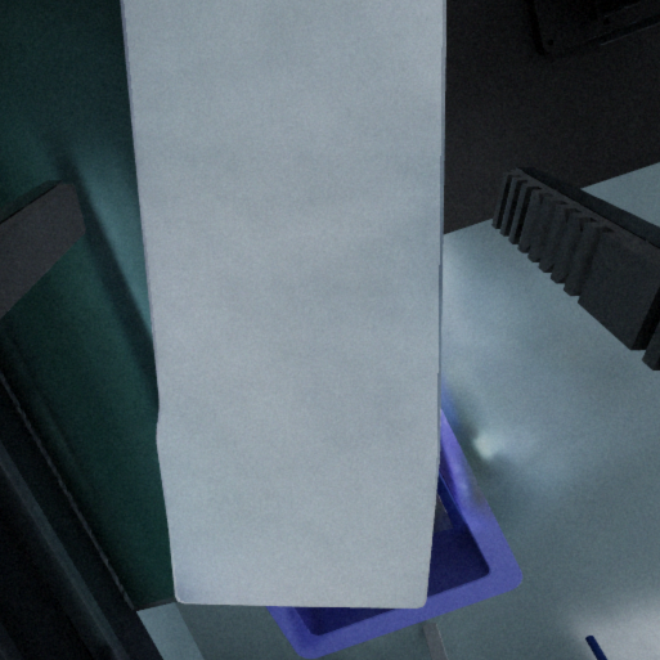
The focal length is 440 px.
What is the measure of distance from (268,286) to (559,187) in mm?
61

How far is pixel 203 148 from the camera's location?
0.291ft

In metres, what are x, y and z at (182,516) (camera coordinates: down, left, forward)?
(0.050, 0.042, 0.124)

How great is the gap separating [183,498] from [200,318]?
2.06 inches

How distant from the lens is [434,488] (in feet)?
0.415

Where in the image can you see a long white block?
[251, 194]

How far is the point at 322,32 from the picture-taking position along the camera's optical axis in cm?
8.3

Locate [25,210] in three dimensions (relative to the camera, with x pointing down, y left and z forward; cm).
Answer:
(-2.2, 5.6, 7.2)

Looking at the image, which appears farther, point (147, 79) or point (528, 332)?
point (528, 332)

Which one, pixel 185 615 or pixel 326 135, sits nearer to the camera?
pixel 326 135

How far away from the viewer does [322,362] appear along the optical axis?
0.362 ft

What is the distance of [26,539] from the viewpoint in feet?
0.499

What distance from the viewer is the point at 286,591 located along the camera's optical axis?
136 millimetres

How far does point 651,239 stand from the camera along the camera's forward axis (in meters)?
0.066

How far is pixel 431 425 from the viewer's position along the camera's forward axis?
0.119 m

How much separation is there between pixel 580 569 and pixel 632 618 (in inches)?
8.34

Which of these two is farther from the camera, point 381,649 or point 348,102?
point 381,649

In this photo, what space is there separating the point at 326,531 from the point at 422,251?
8.0 cm
